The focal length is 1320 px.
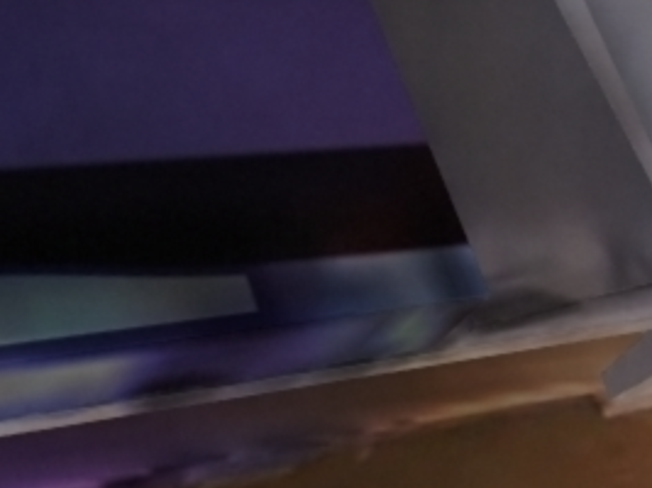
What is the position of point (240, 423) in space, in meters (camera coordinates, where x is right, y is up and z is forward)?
(-0.042, -0.089, 0.654)

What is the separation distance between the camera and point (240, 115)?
514mm

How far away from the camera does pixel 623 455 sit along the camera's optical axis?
2.444 feet

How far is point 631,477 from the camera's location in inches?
29.10

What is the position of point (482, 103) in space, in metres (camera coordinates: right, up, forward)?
(0.076, 0.068, 0.639)

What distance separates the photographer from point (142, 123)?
49.3 centimetres

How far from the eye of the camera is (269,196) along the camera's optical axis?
500 millimetres

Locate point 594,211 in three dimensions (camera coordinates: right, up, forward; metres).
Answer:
(0.130, 0.016, 0.634)

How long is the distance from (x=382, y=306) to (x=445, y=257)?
0.133 feet

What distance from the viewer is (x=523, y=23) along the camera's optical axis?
681 mm

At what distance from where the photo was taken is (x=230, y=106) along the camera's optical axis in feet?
1.687

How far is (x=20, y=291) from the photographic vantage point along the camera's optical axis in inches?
17.23

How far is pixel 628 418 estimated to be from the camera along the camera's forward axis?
76.0 cm
